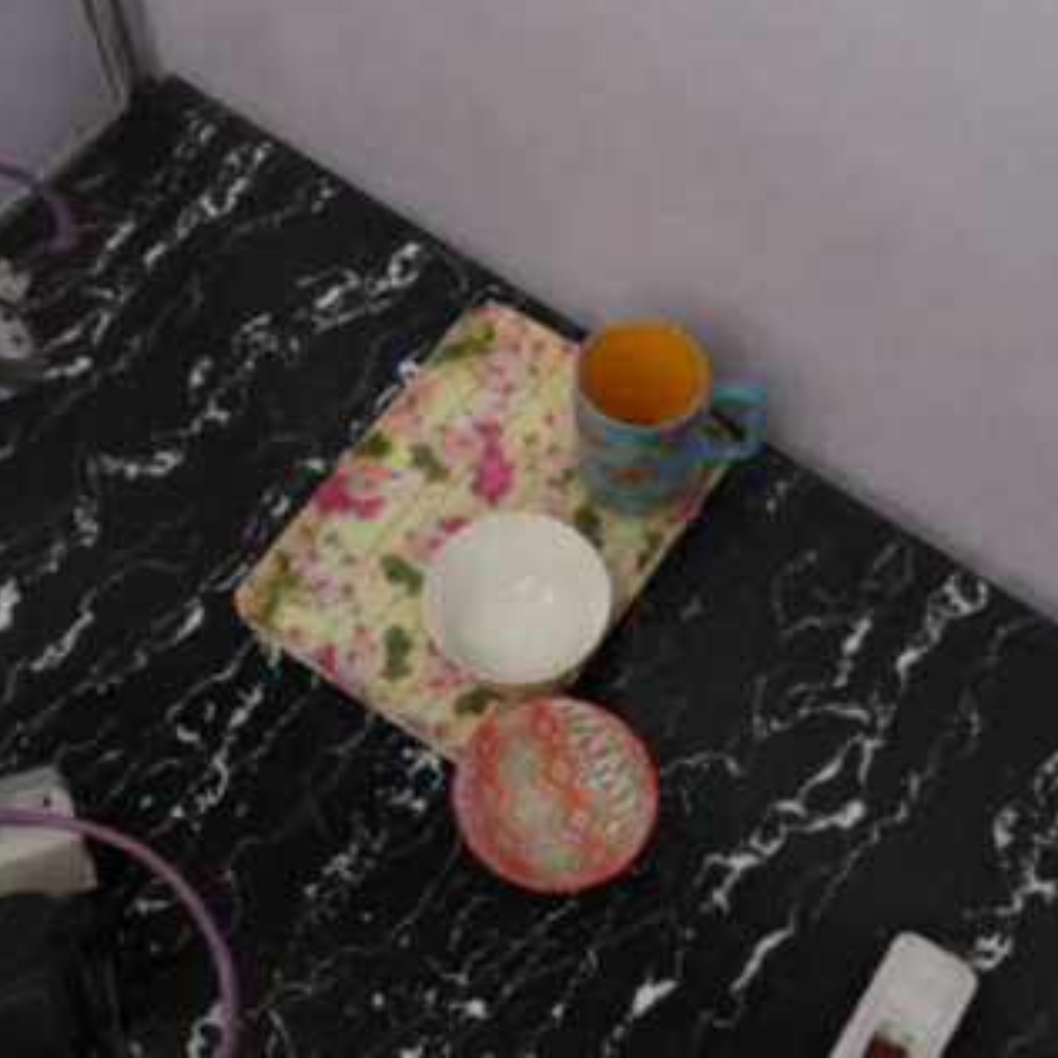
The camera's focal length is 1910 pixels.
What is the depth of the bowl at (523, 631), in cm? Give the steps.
True size ≈ 11.9 cm
Edge pixels: (450, 666), (582, 534)
Apparent size = sqrt((582 - 450)^2 + (666 - 534)^2) = 187 px
Distance = focal length * true size / apparent size = 1910 * 11.9 / 187 = 121.5 cm
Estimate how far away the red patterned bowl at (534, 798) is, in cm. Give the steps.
True size ≈ 11.8 cm
Edge pixels: (451, 795), (656, 795)
Apparent size = 656 - 451 = 205 px
Distance = focal length * true size / apparent size = 1910 * 11.8 / 205 = 109.9 cm
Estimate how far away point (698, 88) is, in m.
1.095
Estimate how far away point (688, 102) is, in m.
1.111
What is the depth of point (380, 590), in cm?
124.2
